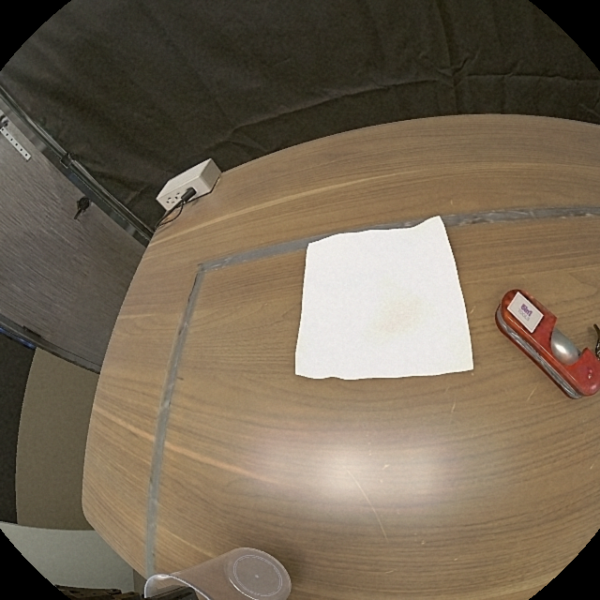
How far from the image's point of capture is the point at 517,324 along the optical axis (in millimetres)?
142

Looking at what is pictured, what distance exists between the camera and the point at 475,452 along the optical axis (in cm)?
13.6

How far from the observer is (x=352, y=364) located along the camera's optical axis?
207 mm

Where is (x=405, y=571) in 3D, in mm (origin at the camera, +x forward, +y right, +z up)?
(106, 79, -203)

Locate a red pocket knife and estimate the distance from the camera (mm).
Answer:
(513, 319), 145 mm

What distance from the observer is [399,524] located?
0.13 m

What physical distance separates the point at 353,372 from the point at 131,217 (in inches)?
26.50

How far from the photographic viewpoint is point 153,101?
0.33 m

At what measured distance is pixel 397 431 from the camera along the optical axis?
0.17 metres

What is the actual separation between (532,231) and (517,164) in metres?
0.13

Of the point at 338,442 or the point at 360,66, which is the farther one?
the point at 360,66

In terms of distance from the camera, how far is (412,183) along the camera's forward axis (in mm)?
279

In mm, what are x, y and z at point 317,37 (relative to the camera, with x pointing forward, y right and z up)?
(246, 26, 394)

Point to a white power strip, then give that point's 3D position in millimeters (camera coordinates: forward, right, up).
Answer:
[198,181], at (445, -199, 232)

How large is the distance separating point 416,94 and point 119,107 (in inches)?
22.07

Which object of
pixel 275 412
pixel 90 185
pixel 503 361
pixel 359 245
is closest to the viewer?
pixel 503 361

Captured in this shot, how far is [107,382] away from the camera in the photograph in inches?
13.24

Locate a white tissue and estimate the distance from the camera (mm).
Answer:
[412, 288], 217 mm

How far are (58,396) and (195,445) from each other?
4.677 ft

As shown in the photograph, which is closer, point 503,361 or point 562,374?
point 562,374
